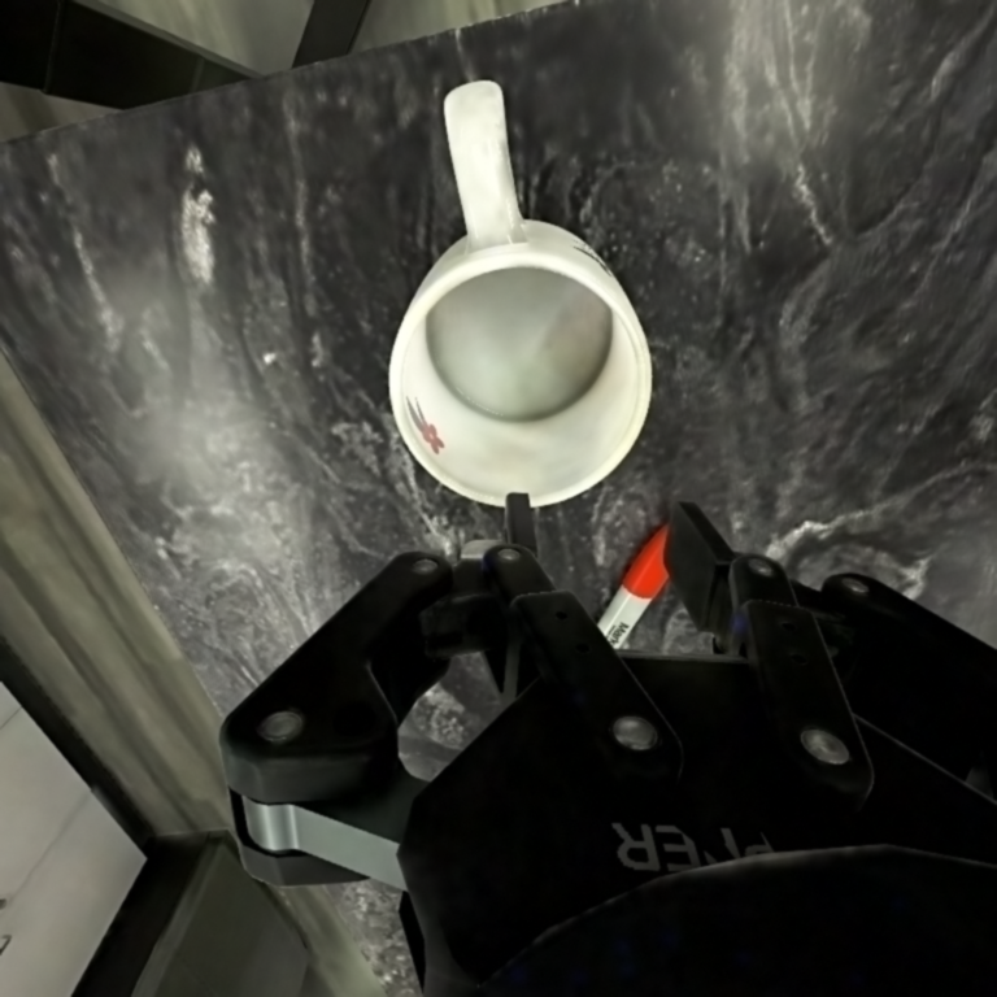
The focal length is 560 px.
What translation of the gripper, in its own frame, lands the fingertips on the red capped marker pen at (623, 610)?
right by 45 mm, down by 123 mm, forward by 131 mm
How much lateral travel brings the tool tip in line with the white mug at (527, 316)?
left by 17 mm
Vertically, in the gripper's view, how far is the white mug at (527, 316) from the jaws' center line?
up by 49 mm
Please report the distance between the fingertips and the spot at (229, 295).
approximately 222 mm
distance left right from fingers to the spot at (0, 269)?
left by 276 mm
